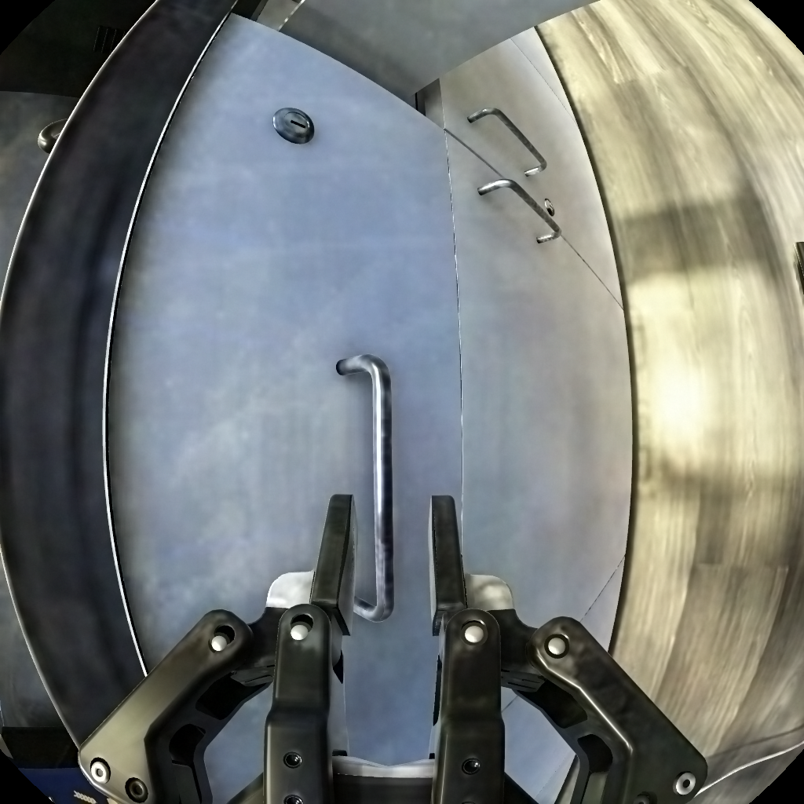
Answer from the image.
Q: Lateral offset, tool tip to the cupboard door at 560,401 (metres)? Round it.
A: 0.15 metres right
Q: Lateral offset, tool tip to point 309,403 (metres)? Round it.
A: 0.03 metres left
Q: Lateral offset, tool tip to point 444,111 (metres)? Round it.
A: 0.04 metres right
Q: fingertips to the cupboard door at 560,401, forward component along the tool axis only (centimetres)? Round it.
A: 19 centimetres
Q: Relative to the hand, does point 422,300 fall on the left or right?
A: right
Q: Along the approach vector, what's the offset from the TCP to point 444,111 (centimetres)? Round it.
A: 23 centimetres
